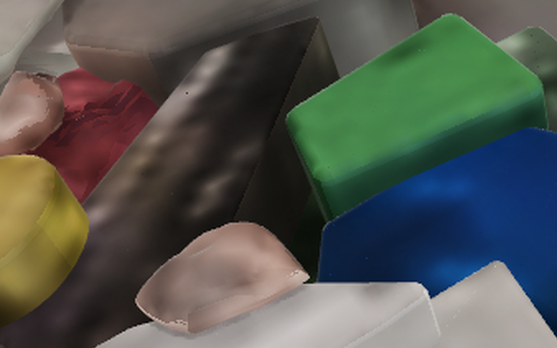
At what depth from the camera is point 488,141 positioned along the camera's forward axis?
218 mm

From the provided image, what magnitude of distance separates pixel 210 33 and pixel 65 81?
4.3 cm

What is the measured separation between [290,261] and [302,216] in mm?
89

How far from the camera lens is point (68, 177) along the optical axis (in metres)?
0.257

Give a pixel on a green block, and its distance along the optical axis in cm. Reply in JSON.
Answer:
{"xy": [396, 134], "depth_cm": 21.4}

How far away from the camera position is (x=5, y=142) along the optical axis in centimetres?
24.9

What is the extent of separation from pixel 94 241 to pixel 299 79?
0.211ft

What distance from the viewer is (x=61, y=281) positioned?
0.223 m

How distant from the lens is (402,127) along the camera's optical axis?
215mm

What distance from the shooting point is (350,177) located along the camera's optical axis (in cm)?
21.3

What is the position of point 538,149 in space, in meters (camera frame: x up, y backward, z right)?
(0.006, -0.213, 0.056)

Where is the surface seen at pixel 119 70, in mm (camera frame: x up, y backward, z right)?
(27, -278, -42)

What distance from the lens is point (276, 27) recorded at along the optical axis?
26.7 cm

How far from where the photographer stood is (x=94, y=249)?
228 mm
